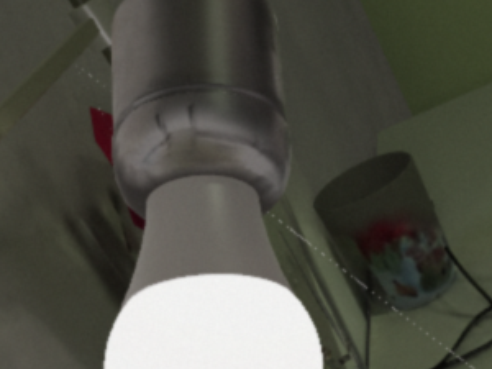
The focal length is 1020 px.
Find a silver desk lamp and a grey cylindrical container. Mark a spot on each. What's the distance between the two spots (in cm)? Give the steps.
Silver desk lamp: at (182, 358), depth ≈ 25.6 cm
Grey cylindrical container: at (391, 264), depth ≈ 133.0 cm
Difference across the image ≈ 18.8 cm
Depth difference = 133.0 - 25.6 = 107.4 cm
Straight-line distance = sqrt(difference across the image^2 + depth difference^2) = sqrt(18.8^2 + 107.4^2) = 109.0 cm
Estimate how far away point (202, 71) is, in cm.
29.1
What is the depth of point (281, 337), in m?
0.263
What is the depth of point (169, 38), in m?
0.296
